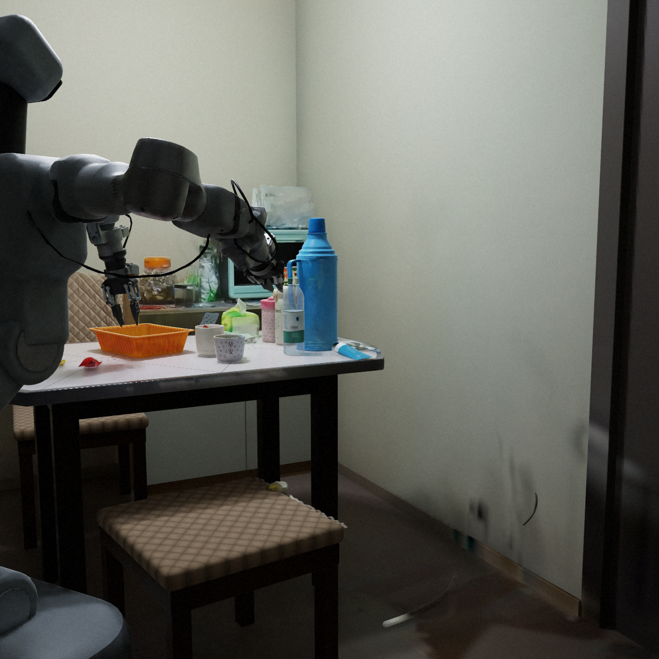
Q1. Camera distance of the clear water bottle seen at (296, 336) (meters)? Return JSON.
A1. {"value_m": 2.07}

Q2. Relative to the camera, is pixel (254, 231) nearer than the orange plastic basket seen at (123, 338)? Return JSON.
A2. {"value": true}

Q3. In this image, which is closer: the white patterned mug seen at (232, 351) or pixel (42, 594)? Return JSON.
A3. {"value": "pixel (42, 594)"}

